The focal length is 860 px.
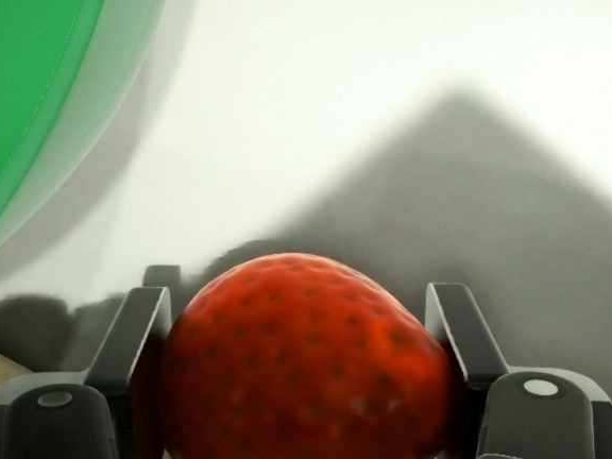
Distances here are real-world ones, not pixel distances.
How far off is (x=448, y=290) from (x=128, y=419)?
56mm

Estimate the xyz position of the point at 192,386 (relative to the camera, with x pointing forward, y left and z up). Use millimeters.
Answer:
(123, 16, -22)

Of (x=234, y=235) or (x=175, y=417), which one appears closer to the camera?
(x=175, y=417)

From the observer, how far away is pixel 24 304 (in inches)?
6.93

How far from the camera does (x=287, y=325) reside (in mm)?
120

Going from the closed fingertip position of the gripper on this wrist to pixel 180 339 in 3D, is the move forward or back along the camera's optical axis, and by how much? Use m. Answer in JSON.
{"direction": "back", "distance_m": 0.021}

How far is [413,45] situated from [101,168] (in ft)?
0.21

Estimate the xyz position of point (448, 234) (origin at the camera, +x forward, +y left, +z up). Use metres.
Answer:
(0.160, -0.026, -0.001)

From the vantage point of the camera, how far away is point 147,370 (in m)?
0.12

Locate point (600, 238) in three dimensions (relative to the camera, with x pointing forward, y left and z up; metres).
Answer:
(0.156, -0.053, -0.002)

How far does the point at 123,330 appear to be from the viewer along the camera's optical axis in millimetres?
126

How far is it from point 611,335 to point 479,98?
49 millimetres

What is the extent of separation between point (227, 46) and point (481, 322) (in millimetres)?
72

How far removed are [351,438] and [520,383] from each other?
24 millimetres

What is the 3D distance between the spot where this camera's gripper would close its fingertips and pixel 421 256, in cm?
2.8

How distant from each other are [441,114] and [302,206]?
0.102 ft

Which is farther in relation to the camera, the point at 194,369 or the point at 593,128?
the point at 593,128

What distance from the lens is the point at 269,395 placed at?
0.12 meters

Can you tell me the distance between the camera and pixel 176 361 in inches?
5.01

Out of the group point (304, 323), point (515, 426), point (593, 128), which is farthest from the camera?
point (593, 128)

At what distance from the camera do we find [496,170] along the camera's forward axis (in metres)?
0.16

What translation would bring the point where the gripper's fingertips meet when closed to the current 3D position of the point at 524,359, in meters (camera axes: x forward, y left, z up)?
(0.010, -0.042, -0.006)

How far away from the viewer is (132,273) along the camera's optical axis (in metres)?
0.17

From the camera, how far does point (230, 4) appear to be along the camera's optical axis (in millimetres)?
161

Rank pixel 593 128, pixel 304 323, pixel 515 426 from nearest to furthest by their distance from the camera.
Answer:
pixel 515 426, pixel 304 323, pixel 593 128

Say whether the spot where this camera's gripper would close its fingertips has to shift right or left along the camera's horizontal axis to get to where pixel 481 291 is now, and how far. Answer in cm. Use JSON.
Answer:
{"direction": "right", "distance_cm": 3.4}

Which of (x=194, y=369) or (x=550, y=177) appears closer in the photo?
(x=194, y=369)
